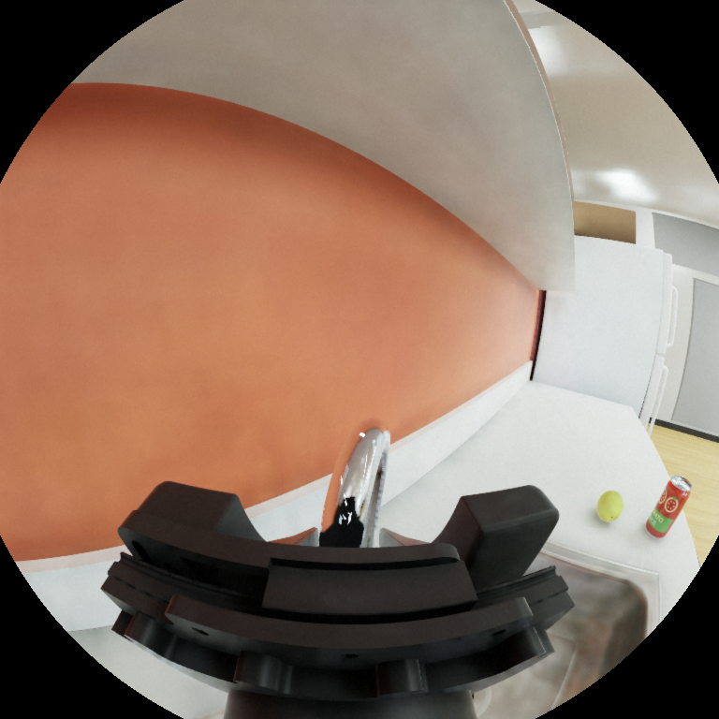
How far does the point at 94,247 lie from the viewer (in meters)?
0.108

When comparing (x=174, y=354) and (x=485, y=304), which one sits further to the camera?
(x=485, y=304)

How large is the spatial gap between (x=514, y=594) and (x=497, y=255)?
71.9 centimetres

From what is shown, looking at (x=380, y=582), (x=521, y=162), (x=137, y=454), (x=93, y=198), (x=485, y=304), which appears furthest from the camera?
(x=485, y=304)

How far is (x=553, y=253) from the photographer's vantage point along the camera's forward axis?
0.507 meters

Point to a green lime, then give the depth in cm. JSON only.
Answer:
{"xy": [611, 511], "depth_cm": 26.9}

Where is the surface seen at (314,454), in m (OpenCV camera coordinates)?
(-0.050, 0.104, 0.288)

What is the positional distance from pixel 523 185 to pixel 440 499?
1.592 feet

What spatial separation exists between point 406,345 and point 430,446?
0.679 feet

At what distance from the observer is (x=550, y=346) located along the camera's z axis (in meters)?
1.187

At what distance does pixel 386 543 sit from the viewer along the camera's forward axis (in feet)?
0.367

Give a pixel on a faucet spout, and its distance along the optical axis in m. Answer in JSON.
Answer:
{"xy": [359, 465], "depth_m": 0.114}

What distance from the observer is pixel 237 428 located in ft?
0.710

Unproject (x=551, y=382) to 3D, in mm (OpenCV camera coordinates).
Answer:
(1007, 120, 1197)

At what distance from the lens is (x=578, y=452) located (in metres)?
0.532

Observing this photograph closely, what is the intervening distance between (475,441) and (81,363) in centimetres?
71.7

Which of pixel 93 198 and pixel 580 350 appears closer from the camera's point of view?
pixel 93 198

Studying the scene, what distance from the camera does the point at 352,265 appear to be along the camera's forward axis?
0.896ft

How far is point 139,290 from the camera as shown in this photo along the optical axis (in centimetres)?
14.0
